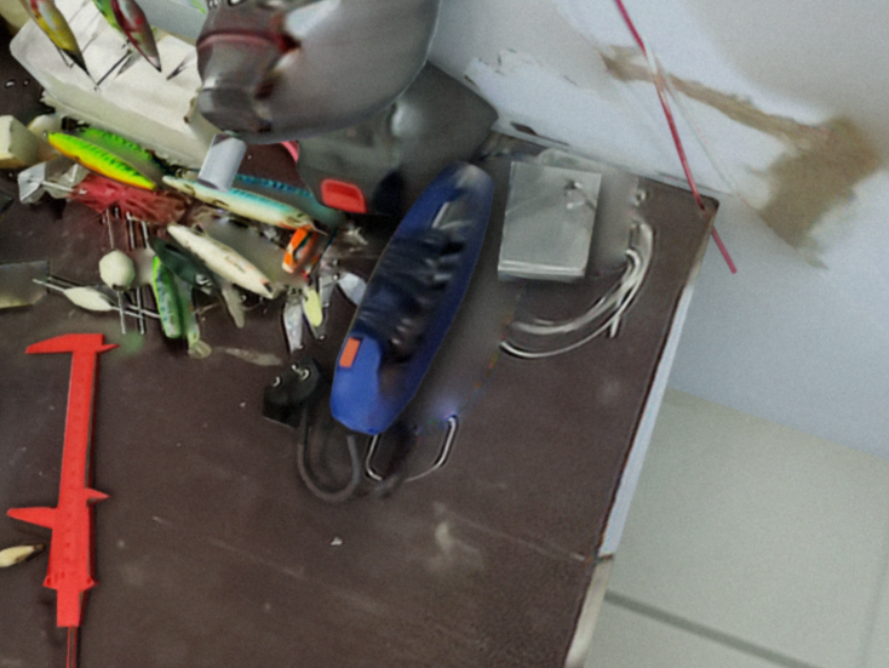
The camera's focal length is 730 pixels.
To grasp the clear plastic box at <533, 233>, the gripper must open about 2.6 in.
The estimated depth of the red caliper at <75, 576> from the camera is 19.7 in.
